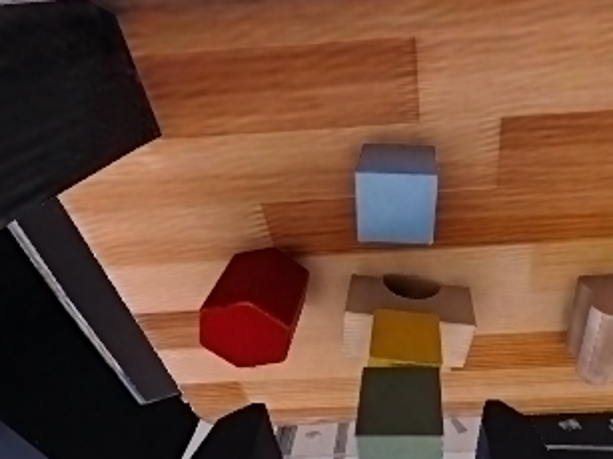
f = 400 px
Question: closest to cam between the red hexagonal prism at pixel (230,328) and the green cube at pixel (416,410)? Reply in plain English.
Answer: Between the red hexagonal prism at pixel (230,328) and the green cube at pixel (416,410), the one that comes first in depth is the green cube.

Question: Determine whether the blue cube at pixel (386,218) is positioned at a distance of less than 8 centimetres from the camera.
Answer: no

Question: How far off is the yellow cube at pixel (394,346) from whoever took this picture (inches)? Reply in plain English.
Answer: The distance from the camera to the yellow cube at pixel (394,346) is 6.0 inches.

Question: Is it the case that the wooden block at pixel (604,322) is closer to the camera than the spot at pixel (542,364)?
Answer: yes

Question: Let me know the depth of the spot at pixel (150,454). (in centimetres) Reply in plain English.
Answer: The camera sees the spot at pixel (150,454) at a depth of 50.5 centimetres.

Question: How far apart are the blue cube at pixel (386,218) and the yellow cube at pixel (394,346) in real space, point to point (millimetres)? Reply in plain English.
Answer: The vector from the blue cube at pixel (386,218) to the yellow cube at pixel (394,346) has a length of 51 millimetres.

